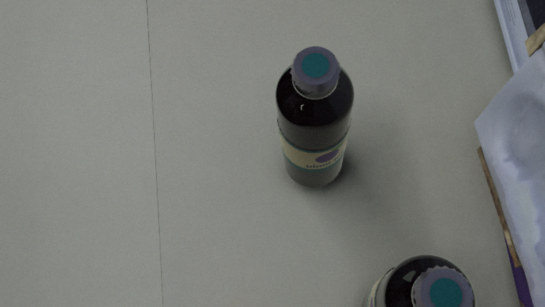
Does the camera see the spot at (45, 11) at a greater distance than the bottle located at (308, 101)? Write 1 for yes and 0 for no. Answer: 1
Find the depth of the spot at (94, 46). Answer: 53.7 centimeters
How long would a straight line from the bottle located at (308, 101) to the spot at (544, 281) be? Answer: 19.7 centimeters
